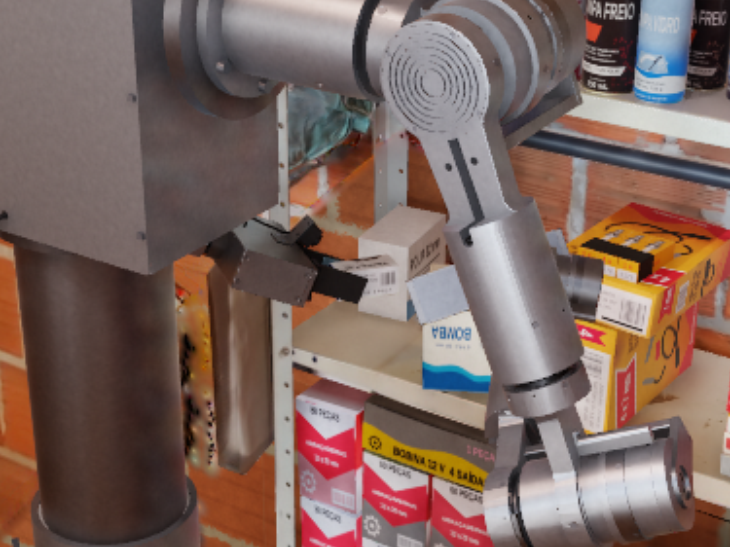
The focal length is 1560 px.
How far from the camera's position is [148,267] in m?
1.213

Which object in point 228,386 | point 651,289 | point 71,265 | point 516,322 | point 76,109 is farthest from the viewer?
point 228,386

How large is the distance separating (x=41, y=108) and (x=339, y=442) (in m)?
0.850

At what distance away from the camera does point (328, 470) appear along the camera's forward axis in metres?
1.989

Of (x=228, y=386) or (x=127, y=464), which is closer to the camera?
(x=127, y=464)

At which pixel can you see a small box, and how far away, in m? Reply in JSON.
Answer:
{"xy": [378, 265], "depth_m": 1.696}

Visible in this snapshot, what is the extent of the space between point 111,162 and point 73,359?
0.226 m

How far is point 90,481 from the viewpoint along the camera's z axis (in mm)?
1396

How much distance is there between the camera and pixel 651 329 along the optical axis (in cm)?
162.3

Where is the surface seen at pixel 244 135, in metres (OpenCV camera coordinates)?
(-0.099, -0.113, 1.278)

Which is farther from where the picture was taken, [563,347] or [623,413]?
[623,413]

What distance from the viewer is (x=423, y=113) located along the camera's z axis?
1042 millimetres

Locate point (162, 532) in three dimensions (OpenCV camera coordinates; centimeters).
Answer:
(-18.7, 23.9, 143.9)

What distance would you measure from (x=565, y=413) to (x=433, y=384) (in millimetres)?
723

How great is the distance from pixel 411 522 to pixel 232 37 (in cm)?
93.6

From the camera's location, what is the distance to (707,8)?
1.526m

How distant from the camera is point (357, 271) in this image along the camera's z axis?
1684 millimetres

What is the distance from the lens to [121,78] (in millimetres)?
1154
